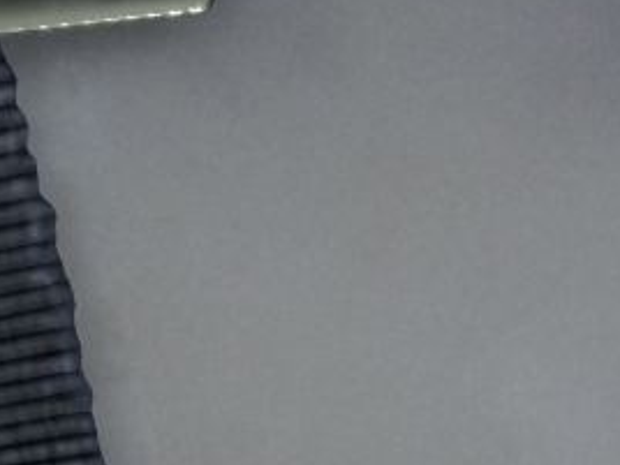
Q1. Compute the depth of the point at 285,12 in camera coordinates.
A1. approx. 33.9cm

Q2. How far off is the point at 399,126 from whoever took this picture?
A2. approx. 33.8cm

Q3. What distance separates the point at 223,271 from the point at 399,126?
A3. approx. 2.9cm

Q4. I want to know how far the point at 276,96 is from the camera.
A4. approx. 33.7cm

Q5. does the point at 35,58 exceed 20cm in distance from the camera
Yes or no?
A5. yes

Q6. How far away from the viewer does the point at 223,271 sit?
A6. approx. 33.3cm

